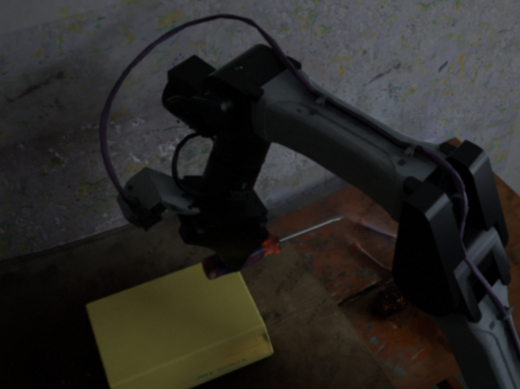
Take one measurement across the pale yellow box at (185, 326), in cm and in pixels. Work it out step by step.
Physical size ~ 19.4 cm
Edge pixels: (101, 361), (252, 299)
Apparent size = sqrt((252 - 101)**2 + (361 - 299)**2) = 163 px
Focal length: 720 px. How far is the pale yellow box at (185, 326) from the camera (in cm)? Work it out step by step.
Distance from the camera = focal length * physical size / apparent size = 720 * 19.4 / 163 = 85.7 cm
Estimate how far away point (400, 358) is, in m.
0.942
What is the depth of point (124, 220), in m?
1.042
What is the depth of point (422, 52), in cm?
112.2
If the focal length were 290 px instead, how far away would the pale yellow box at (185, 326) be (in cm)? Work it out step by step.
Distance from the camera = focal length * physical size / apparent size = 290 * 19.4 / 163 = 34.5 cm
